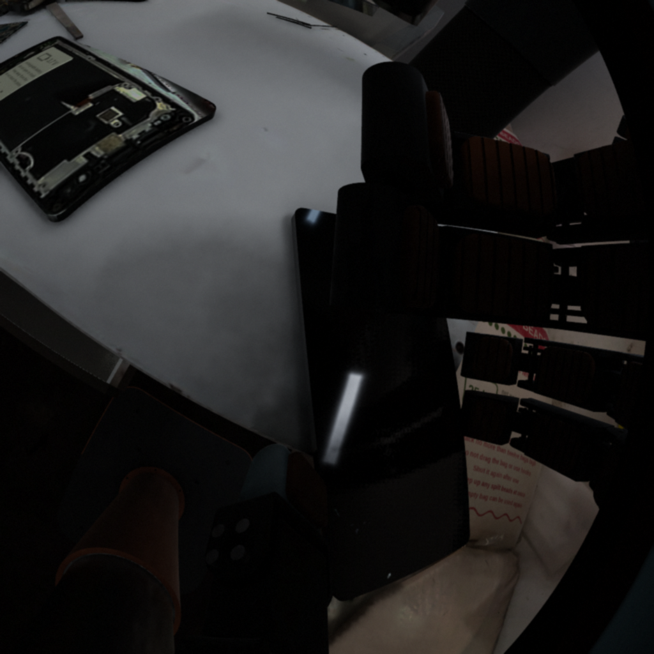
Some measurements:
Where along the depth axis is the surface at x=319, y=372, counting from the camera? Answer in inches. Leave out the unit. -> 4.1
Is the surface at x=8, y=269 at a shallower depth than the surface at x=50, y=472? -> yes
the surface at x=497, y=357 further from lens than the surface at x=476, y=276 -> yes
